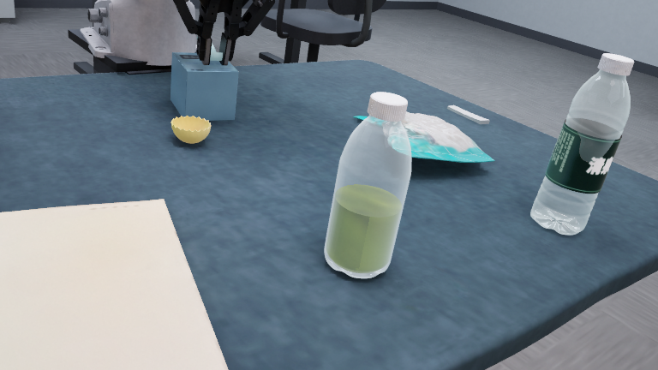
Q1. Give an estimate of the distance between the translucent bottle at [359, 202] and the yellow scalloped small cup at [186, 128]. In centimeters, please. Round it. Write numbers in words.
A1. Thirty-three centimetres.

Q2. Give an estimate of the distance between the white strip at [460, 110] and the spot at pixel [151, 270]. In centimeters, please. Round it. Write numbers in words.
A2. Sixty-seven centimetres.

Q3. Give an estimate of the distance between the spot at pixel [12, 260] and the clear water bottle at [584, 136]. In centimeters, please. Round it. Write numbers in words.
A3. Fifty-three centimetres.

Q4. Give an estimate of the distance between the spot at pixel [159, 277] and the spot at pixel [95, 26]. In centimeters, please. Round it. Write numbers in words.
A4. Seventy-two centimetres.

Q5. Give an estimate of the distance between the spot at pixel [123, 360] and the spot at pixel [48, 209]. In centimeters, please. Round it. Write numbers in words.
A5. Twenty-one centimetres.

Q6. The translucent bottle at [359, 202] and the yellow scalloped small cup at [186, 128]: which one is nearer to the camera?
A6. The translucent bottle.

Q7. How far is the white strip at [460, 110] from me, looking through this camera (centimeters)? Round it. Write numbers in words.
A7. One hundred centimetres.

Q8. Tell which is farther away: the spot at pixel [151, 270] or the clear water bottle at [584, 136].
A8. The clear water bottle at [584, 136].

